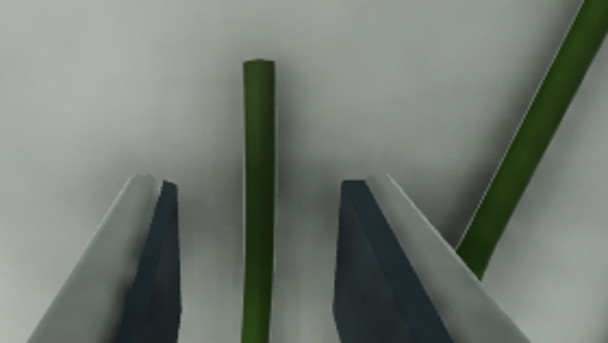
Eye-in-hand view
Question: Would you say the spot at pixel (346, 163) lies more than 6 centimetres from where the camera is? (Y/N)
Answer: Y

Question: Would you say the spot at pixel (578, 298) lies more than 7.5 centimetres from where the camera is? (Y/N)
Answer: Y

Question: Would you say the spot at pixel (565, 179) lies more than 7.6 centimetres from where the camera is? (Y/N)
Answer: Y

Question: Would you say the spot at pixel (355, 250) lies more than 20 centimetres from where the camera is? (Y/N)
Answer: N

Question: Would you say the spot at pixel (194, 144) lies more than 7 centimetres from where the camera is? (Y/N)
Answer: Y

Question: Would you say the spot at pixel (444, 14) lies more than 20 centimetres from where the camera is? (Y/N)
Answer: N

